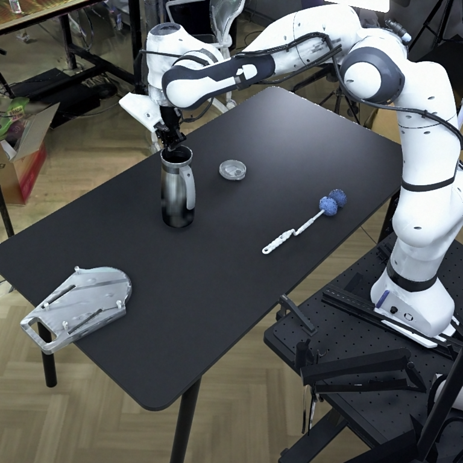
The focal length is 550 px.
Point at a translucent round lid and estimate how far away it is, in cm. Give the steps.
Location: (237, 167)
Edges: (219, 170), (245, 170)
Apparent span = 245 - 219 = 26 px
True span ≈ 8.6 cm
Distance = focal length × true span / apparent span = 550 × 8.6 / 26 = 181.9 cm
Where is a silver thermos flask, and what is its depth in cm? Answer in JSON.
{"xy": [172, 167], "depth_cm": 142.0}
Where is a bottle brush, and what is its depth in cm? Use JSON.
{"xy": [329, 204], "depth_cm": 163.7}
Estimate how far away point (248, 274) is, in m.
1.50
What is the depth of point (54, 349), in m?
1.29
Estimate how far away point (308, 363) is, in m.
1.31
